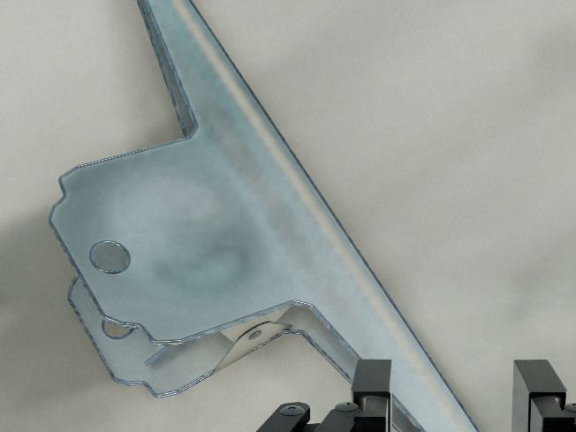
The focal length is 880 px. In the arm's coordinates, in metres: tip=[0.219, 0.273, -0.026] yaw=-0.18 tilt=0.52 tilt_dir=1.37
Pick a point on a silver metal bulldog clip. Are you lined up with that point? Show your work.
Silver metal bulldog clip: at (238, 198)
Going straight down, the gripper lands at: (441, 425)
Offset right in the image: about -0.053 m
Offset up in the image: about 0.059 m
Image right, in the arm's axes = (cos(yaw), sin(yaw)) = (cos(-0.18), sin(-0.18)) = (0.984, -0.179)
Image up, in the arm's axes = (-sin(yaw), cos(yaw)) = (0.179, 0.984)
Move = offset right * image right + offset up * image up = -0.053 * (0.984, -0.179) + 0.059 * (0.179, 0.984) = (-0.042, 0.068) m
Goal = tip + move = (0.219, 0.273) + (-0.042, 0.068) = (0.177, 0.341) m
Distance to move = sqrt((-0.042)^2 + 0.068^2) = 0.080 m
Lined up (within 0.02 m)? 0.080 >= 0.02, so no
